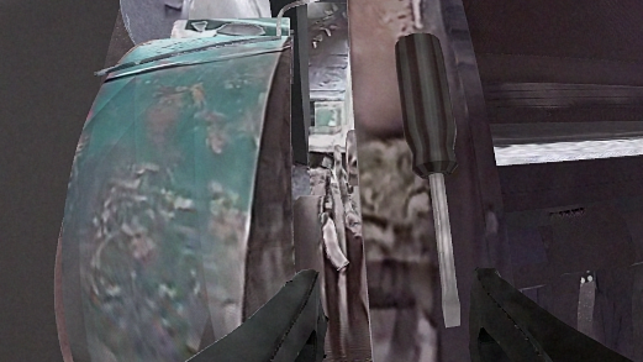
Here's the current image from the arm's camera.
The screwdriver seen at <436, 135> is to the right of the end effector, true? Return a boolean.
True
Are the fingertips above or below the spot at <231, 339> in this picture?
Above.
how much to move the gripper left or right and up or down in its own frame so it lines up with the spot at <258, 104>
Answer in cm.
8.6 cm to the left / 1.2 cm down.
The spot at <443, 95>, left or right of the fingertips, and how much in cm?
2.1 cm to the right.
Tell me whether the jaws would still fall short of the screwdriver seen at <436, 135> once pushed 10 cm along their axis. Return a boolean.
False
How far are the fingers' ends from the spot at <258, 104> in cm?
20.8 cm.
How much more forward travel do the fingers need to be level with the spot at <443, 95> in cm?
8.1 cm.
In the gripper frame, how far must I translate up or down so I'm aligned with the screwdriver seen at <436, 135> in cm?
1.2 cm up.
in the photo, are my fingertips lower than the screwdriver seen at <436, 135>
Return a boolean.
True.
